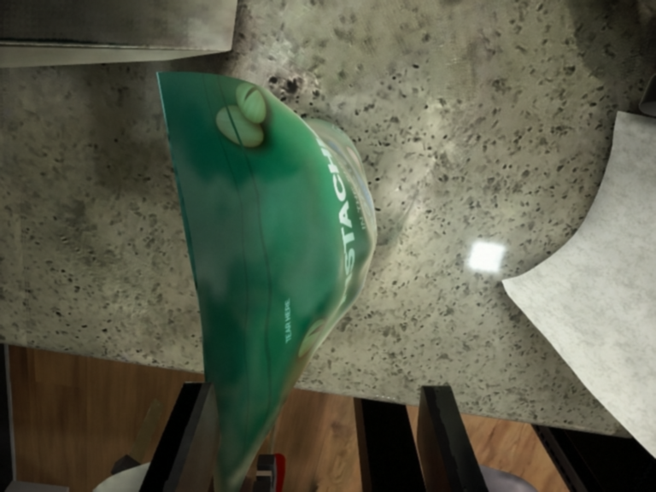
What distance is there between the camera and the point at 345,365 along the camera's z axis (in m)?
0.339

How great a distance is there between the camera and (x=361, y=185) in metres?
0.229

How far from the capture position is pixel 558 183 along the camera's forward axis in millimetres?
288

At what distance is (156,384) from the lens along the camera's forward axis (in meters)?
1.411

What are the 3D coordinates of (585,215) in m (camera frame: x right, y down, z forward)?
(0.167, -0.020, 0.297)

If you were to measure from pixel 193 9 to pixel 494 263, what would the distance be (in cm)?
24.0

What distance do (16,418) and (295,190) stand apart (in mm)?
1726

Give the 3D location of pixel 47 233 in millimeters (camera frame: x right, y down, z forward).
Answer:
(-179, -8, 294)

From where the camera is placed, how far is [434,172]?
0.284 meters

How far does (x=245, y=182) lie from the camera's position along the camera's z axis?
0.123 m

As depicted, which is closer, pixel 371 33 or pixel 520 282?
pixel 371 33

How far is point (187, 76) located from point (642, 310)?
266mm

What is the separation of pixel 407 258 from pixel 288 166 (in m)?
0.183

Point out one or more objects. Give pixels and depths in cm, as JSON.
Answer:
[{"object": "green nut bag", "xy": [282, 254], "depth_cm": 14.0}]

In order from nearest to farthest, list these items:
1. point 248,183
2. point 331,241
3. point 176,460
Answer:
point 176,460 → point 248,183 → point 331,241

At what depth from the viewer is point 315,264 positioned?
0.515 ft

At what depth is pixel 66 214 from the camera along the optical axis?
0.289 meters

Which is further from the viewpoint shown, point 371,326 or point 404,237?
point 371,326
